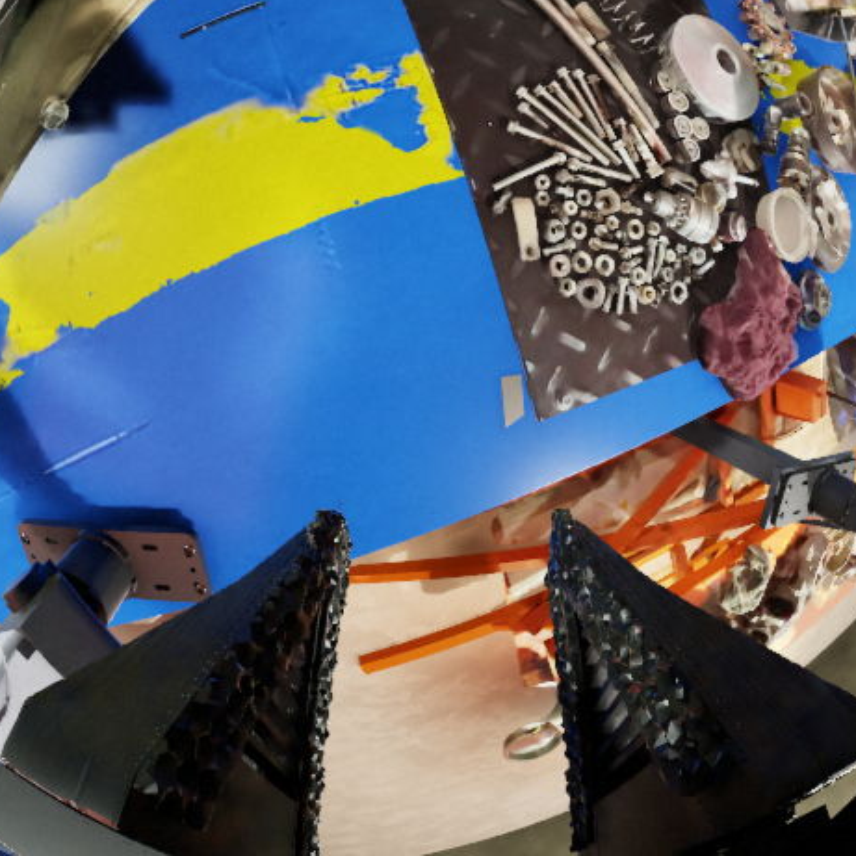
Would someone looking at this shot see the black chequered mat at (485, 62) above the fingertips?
yes
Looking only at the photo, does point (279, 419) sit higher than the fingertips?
yes
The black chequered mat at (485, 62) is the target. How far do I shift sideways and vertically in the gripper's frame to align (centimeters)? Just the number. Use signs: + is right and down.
(+2.7, -17.2)
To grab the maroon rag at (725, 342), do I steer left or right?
right
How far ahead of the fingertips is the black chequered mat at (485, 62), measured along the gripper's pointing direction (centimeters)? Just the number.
28.2
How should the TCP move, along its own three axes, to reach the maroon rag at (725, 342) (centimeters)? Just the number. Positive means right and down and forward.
(+23.6, +3.7, +24.2)
